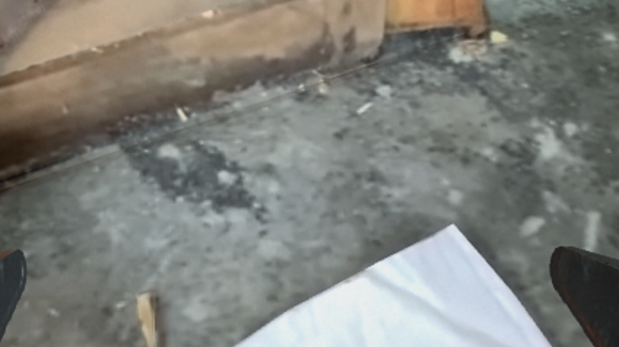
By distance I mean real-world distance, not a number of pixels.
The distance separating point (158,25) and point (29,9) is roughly 0.074 m.
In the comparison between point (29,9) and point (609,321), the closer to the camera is point (609,321).
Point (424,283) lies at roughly 0.380 m from the camera.
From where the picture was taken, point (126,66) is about 0.384 m away.
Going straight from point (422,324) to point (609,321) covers 0.265 m.
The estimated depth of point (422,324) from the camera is 0.362 m.
